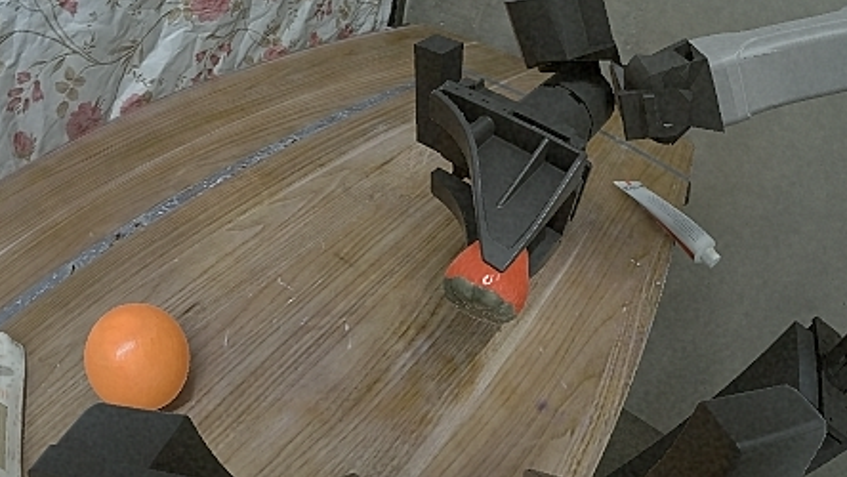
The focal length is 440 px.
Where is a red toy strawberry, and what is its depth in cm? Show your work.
Location: (464, 285)
Edge pixels: (444, 275), (527, 289)
Size in pixels = √((527 - 444)² + (289 - 275)²) = 84 px
Real size ≈ 4.1 cm
Distance = focal length × real size / size in pixels = 440 × 4.1 / 84 = 21.5 cm
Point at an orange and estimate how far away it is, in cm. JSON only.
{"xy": [124, 352], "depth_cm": 22.1}
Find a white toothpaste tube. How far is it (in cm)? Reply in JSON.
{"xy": [670, 222], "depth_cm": 49.6}
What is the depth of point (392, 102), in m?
0.642
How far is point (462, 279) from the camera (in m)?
0.201
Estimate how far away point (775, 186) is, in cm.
70.5
